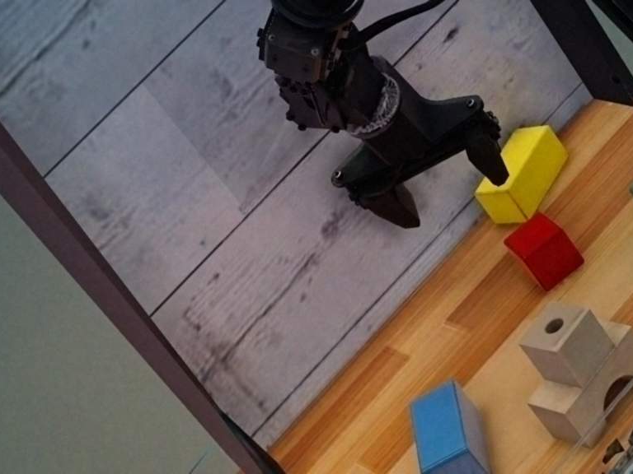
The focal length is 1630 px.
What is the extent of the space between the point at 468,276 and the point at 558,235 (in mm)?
89

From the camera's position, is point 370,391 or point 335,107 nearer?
point 335,107

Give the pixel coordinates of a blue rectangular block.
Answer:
(455, 441)

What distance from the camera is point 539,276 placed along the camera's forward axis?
94.6 centimetres

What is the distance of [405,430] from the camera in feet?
3.07

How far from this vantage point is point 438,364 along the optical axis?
963 mm

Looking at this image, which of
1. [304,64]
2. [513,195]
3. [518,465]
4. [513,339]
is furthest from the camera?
[513,195]

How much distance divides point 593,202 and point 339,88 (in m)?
0.20

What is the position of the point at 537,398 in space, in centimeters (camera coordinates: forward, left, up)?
(83.9, -11.3, -8.3)

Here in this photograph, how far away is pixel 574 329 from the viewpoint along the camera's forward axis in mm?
815

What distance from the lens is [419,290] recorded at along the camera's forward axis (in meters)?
1.03

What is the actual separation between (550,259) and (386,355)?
0.407 ft

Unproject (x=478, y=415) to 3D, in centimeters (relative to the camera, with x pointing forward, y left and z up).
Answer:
(89.9, -8.9, -9.9)

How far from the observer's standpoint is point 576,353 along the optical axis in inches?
32.19

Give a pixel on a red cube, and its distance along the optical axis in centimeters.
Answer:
(558,259), 94.6 centimeters

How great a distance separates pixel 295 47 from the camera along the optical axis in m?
0.79

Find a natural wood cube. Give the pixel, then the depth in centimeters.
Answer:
(569, 349), 81.4 centimeters

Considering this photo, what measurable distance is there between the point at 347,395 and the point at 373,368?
0.077ft

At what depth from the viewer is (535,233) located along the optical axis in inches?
37.42

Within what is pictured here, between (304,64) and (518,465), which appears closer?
(304,64)
